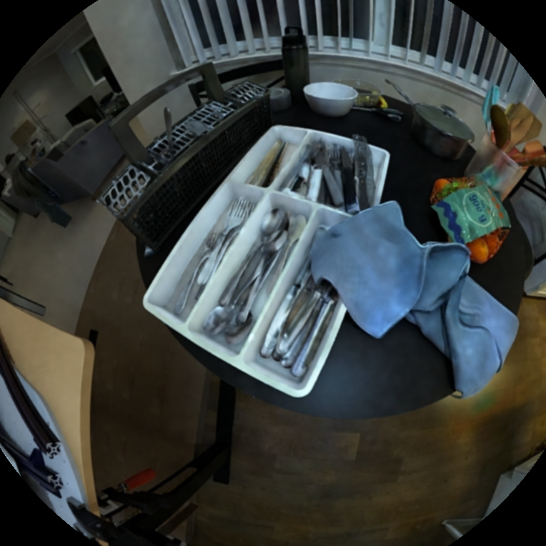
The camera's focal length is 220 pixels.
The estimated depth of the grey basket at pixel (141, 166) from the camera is 324 millimetres.
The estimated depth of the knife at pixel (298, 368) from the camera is 287 millimetres.
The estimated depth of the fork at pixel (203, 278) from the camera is 363 millimetres.
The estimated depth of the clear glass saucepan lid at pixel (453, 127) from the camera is 355 millimetres.
